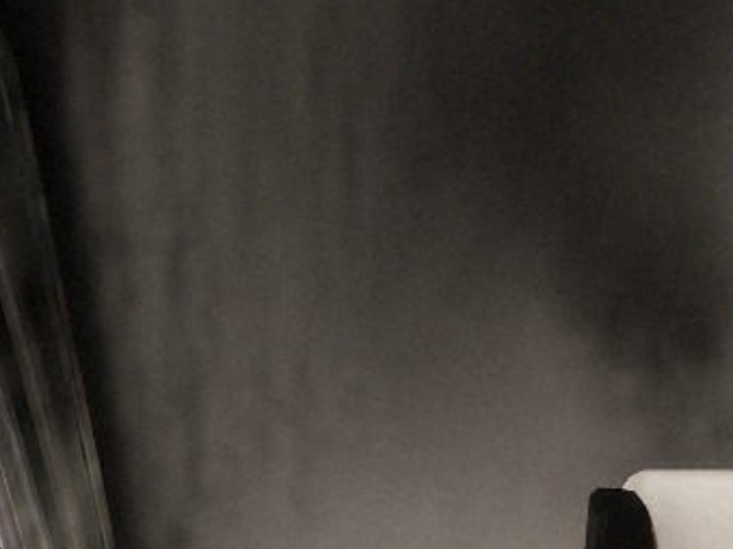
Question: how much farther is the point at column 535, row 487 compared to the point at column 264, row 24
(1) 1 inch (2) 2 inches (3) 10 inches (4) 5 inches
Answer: (2) 2 inches

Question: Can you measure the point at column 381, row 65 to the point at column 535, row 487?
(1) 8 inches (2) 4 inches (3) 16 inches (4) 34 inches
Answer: (2) 4 inches

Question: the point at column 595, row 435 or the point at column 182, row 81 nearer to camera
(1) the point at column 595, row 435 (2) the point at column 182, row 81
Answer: (2) the point at column 182, row 81

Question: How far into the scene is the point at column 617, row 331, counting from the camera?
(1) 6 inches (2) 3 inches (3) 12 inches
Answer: (1) 6 inches

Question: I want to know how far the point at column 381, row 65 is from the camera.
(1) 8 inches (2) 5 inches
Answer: (2) 5 inches

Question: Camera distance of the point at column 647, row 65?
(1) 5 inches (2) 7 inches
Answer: (1) 5 inches

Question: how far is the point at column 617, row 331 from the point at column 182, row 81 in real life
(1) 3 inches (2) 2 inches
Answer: (1) 3 inches

